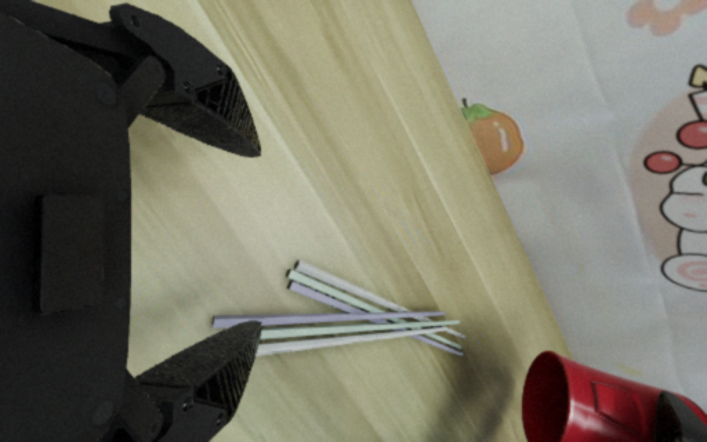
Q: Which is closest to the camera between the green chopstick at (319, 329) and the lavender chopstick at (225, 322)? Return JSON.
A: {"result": "lavender chopstick"}
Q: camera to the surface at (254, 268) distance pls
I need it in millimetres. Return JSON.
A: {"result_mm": 265}
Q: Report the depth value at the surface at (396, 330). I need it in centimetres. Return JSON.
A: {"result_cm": 33.2}
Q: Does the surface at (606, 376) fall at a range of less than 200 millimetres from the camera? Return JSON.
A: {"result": false}
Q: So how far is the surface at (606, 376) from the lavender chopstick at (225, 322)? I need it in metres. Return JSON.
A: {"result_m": 0.338}
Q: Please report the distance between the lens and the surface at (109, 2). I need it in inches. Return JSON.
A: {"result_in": 8.9}
